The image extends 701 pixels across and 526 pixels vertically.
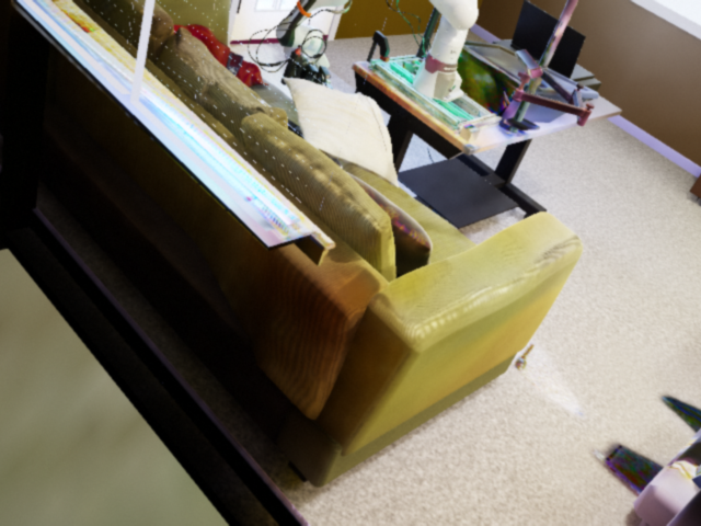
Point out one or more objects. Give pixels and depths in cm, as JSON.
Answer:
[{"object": "white pillow", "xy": [372, 132], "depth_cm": 276.1}]

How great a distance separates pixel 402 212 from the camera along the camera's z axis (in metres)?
2.324

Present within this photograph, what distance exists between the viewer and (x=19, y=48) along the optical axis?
2388 mm

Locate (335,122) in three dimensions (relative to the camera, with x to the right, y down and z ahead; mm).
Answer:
(-50, -476, 2648)

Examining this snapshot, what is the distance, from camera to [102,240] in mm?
2784

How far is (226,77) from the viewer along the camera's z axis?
7.978 feet

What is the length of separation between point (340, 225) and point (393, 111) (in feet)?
3.517

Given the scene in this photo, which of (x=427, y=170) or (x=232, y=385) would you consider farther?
(x=427, y=170)

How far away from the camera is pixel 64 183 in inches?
113.30

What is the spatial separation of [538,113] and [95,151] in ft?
5.617

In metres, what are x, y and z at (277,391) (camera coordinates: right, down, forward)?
(-0.211, 0.373, 2.276)

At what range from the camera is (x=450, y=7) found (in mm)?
2720

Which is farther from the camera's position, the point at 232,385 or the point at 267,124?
the point at 232,385

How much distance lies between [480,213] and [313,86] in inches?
47.50

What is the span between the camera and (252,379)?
7.710 ft

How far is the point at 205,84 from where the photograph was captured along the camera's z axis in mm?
2399

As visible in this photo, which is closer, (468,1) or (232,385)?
(232,385)

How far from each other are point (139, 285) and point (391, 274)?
955 millimetres
